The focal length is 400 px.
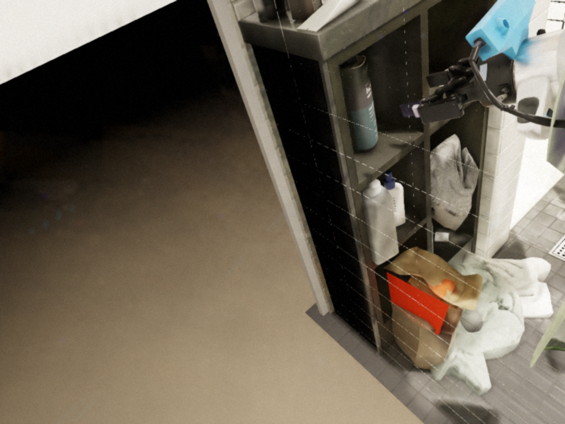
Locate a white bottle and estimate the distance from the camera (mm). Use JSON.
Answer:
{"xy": [380, 245], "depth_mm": 844}

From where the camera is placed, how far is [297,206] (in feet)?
3.157

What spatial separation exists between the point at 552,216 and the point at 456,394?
27.99 inches

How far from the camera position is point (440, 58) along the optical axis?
0.914 m

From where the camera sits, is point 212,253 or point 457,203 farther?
point 212,253

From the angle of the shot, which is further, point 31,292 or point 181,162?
point 181,162

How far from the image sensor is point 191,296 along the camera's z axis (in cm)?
157.5

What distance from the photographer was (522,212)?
1361 mm

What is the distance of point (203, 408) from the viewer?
1232mm

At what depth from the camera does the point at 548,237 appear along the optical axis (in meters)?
1.276

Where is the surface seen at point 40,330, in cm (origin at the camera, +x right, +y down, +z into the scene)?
(-100.9, 49.4, 165.6)

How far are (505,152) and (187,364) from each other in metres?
1.170

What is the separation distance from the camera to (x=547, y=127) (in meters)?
0.512

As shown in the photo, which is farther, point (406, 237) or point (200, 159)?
point (200, 159)

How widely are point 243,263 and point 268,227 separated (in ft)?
0.673

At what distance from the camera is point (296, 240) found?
3.418 ft

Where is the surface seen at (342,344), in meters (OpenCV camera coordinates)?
(0.183, 0.401, 1.200)

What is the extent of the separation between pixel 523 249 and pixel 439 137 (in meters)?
0.519
